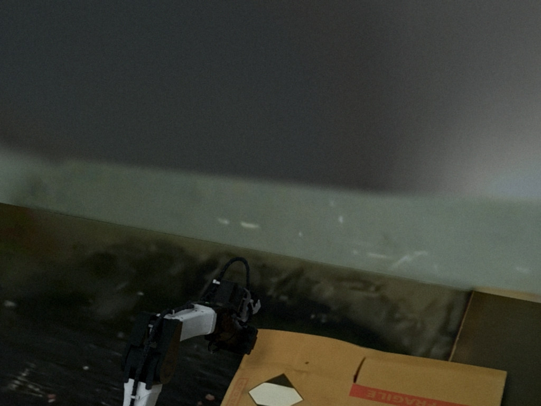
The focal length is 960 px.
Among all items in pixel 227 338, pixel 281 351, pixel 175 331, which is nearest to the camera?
pixel 175 331

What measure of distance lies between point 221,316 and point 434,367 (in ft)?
1.842

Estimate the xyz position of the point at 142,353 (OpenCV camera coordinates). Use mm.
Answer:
(-246, 288, 1847)

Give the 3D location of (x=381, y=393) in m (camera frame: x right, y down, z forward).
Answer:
(0.258, 0.441, 2.230)

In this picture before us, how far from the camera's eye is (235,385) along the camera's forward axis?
228.9 cm

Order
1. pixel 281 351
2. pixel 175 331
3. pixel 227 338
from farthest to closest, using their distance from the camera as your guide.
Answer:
1. pixel 281 351
2. pixel 227 338
3. pixel 175 331

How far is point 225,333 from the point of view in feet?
7.107

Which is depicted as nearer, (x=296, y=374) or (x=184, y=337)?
(x=184, y=337)

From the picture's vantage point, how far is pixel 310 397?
2.225m

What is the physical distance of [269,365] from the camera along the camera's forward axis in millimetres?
2331

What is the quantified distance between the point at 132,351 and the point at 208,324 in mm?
218

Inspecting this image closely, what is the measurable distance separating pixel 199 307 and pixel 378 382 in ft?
1.612

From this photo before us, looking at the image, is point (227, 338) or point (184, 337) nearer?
point (184, 337)

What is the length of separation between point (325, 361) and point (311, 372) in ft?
0.164

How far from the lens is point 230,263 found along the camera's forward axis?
221.8 cm

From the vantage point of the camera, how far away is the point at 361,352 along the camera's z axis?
236.6cm

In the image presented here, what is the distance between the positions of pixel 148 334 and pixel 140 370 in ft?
0.338

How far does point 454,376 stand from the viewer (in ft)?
7.472

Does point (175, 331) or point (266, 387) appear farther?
point (266, 387)

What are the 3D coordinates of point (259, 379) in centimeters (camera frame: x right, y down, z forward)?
(-2.7, 42.0, 228.9)

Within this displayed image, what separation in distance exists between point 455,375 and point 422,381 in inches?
3.25

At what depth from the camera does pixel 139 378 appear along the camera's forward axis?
1.910m

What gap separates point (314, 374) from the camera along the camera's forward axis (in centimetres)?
228.9
